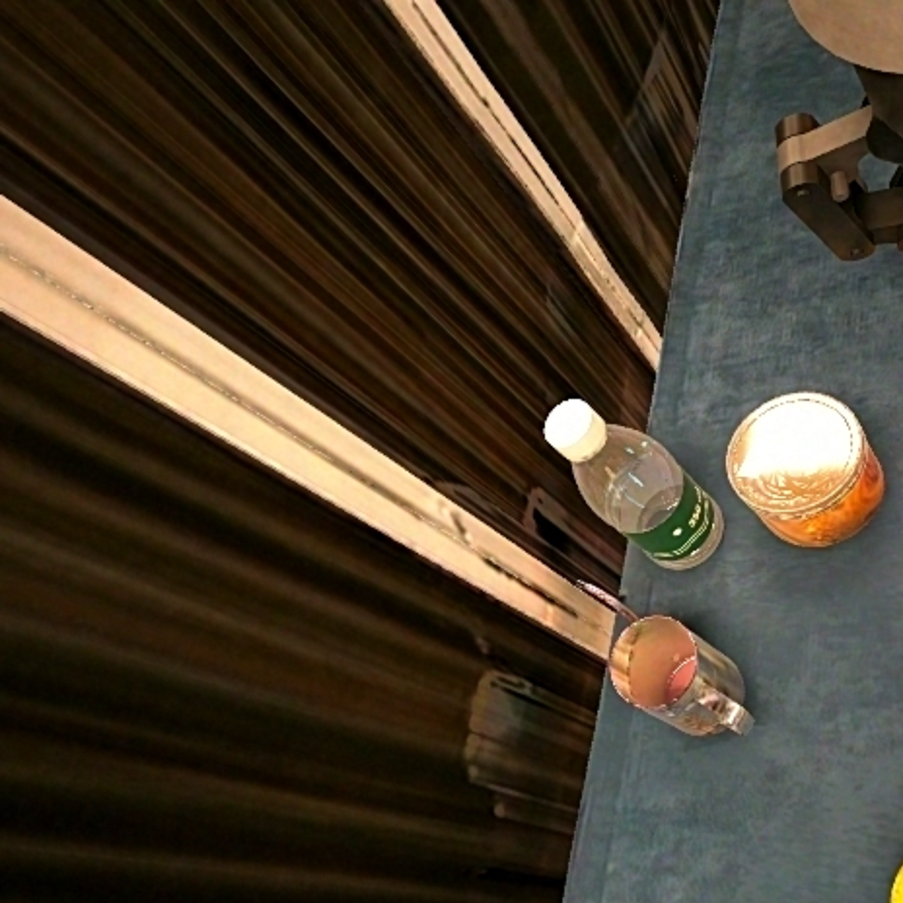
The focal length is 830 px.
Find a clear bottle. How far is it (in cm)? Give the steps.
Location: (629, 489)
Edges: (618, 531), (681, 468)
Size in pixels = sqrt((681 - 618)^2 + (531 - 468)^2) = 89 px
Real size ≈ 5.7 cm
Depth = focal length * real size / size in pixels = 830 * 5.7 / 89 = 53.2 cm
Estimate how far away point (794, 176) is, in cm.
24.9
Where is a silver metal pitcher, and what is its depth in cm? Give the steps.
Location: (643, 660)
Edges: (637, 706), (680, 622)
Size in pixels = sqrt((680 - 637)^2 + (706 - 622)^2) = 94 px
Real size ≈ 5.8 cm
Depth = focal length * real size / size in pixels = 830 * 5.8 / 94 = 51.2 cm
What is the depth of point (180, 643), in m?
0.427
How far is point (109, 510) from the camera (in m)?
0.401
